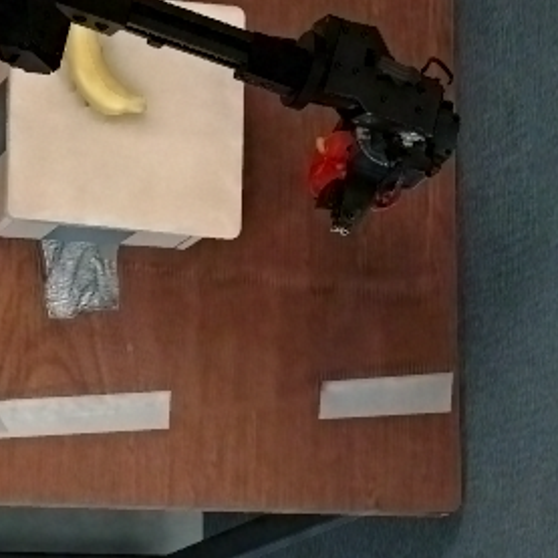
<question>What's the depth to the spot at (x=33, y=210) in feet? Leave out the unit.</question>
<answer>8.6</answer>
<question>What's the depth to the yellow toy banana seen at (x=109, y=95) in feet? Leave out the unit.</question>
<answer>8.6</answer>
<question>What's the depth to the spot at (x=242, y=75) in feet? Leave out the unit.</question>
<answer>8.2</answer>
<question>What's the depth to the spot at (x=313, y=119) in feet? Leave out the unit.</question>
<answer>9.1</answer>
